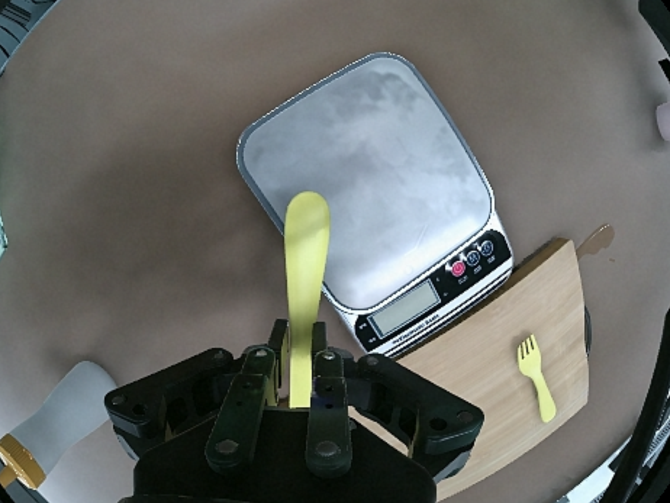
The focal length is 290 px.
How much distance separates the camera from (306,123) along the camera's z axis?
0.549 ft

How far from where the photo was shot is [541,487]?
310 millimetres

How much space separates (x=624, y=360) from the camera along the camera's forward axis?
266 millimetres

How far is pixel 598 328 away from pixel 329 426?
38.1cm

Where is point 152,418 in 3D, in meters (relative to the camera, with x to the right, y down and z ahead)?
(-0.056, 0.052, 0.066)

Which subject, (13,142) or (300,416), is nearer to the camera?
(300,416)

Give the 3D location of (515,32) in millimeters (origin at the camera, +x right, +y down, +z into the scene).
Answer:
(181, -213, 187)

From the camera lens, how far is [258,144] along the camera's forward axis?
167mm

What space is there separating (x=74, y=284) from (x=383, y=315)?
0.988 ft

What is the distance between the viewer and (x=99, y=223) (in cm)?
20.1

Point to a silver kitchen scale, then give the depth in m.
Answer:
[387, 163], 0.174 m

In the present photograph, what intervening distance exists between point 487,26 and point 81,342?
527 mm

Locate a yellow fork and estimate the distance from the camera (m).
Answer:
(525,363), 0.221 m

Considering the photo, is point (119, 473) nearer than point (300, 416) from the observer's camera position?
No

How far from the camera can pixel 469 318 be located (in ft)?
0.694

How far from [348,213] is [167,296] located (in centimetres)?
16.7

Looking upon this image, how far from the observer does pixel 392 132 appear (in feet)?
0.563

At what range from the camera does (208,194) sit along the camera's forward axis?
0.203 m

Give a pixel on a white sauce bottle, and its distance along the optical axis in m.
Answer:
(76, 408), 0.165 m

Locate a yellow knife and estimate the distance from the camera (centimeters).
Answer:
[302, 241], 14.5 centimeters
